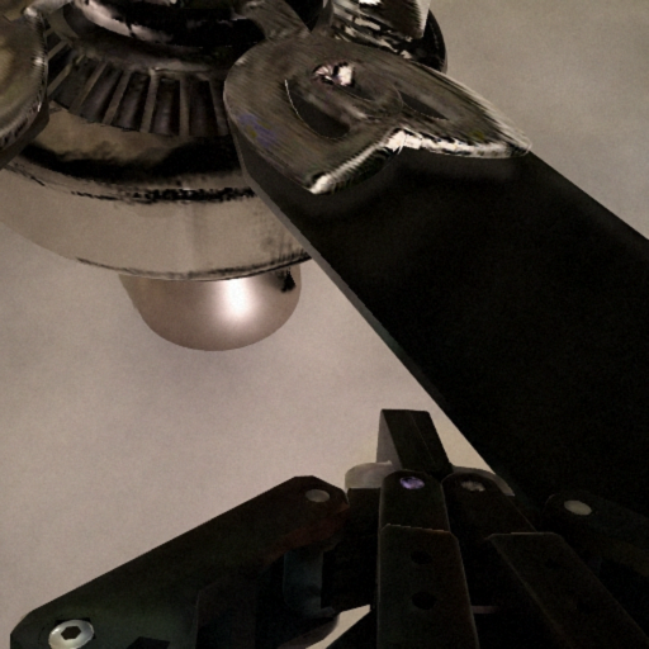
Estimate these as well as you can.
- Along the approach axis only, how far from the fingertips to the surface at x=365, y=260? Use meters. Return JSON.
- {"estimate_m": 0.04}
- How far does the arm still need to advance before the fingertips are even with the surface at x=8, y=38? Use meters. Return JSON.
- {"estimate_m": 0.13}
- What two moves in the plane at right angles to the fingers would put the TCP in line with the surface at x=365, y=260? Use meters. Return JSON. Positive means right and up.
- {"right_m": -0.01, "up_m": 0.04}
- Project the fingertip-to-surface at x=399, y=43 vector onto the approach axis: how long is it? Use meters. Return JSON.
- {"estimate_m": 0.23}
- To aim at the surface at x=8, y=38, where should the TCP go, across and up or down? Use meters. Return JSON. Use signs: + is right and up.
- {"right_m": -0.15, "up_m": 0.12}
